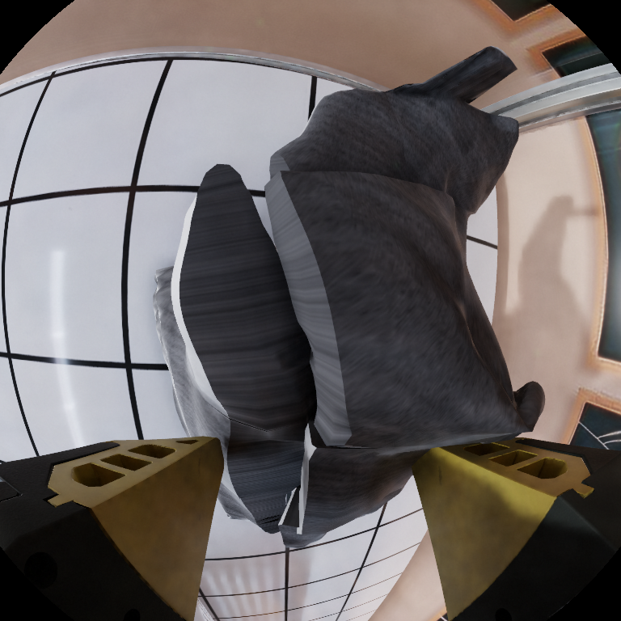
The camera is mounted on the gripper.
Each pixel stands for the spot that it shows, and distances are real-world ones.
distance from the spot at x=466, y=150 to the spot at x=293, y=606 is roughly 51 cm
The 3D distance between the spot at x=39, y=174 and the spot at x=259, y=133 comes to 15 cm.
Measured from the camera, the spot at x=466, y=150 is 9 cm away.
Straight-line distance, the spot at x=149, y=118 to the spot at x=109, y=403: 17 cm.
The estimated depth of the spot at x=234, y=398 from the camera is 7 cm.
